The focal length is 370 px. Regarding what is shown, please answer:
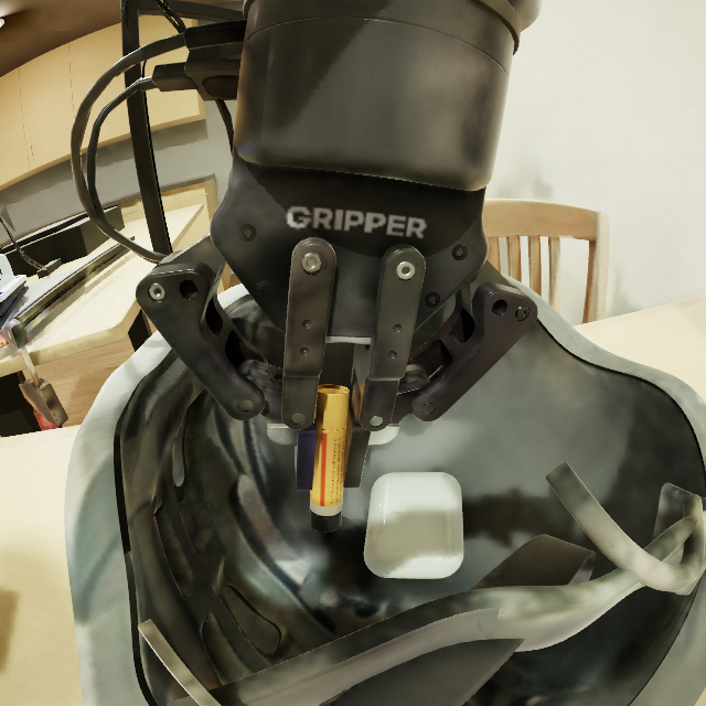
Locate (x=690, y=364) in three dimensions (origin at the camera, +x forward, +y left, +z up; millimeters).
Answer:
(292, -386, -13)

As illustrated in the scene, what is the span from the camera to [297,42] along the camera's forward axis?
5.4 centimetres

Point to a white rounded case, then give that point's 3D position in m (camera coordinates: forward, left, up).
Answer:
(418, 533), at (0.139, -0.028, -0.076)

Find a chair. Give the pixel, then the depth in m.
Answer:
(522, 214), 0.540 m

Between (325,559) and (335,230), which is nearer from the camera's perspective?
(335,230)

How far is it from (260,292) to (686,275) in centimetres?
83.5

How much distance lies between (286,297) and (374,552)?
0.108 meters

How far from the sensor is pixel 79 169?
0.367 feet

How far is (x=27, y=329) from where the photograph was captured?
13.22 inches

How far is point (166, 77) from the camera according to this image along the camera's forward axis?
0.118m

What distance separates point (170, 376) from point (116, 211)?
4.226ft

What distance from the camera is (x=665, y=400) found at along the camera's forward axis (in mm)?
92

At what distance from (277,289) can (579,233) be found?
662 millimetres

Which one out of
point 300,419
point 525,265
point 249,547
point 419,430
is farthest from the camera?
point 525,265

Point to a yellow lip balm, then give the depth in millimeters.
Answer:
(328, 492), 148 millimeters

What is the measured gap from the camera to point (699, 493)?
2.79 inches

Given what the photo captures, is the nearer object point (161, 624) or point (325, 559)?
point (161, 624)

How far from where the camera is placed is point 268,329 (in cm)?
19.3

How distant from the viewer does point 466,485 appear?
0.588 ft

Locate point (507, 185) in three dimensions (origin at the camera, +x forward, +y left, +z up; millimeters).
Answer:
(1061, -519, 559)
